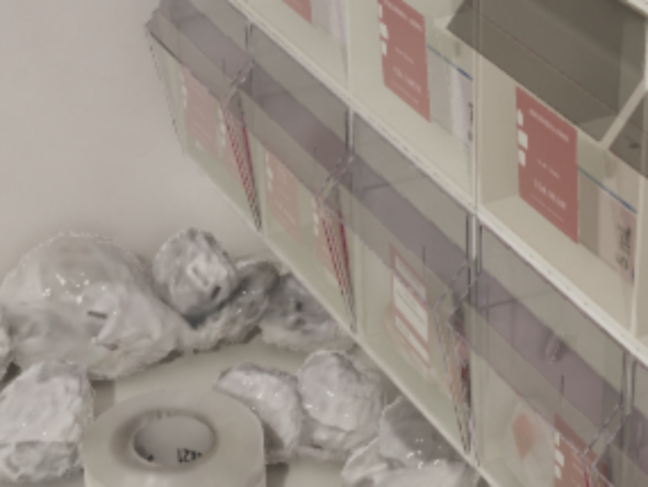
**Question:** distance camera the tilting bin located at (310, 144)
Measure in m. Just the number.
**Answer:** 1.61

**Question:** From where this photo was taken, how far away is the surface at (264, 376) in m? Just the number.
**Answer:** 1.77

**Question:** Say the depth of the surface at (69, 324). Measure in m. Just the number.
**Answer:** 1.87

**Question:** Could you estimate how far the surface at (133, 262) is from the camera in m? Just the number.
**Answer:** 1.92

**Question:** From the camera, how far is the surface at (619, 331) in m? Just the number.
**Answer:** 1.24

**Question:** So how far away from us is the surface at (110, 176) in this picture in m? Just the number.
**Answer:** 2.00

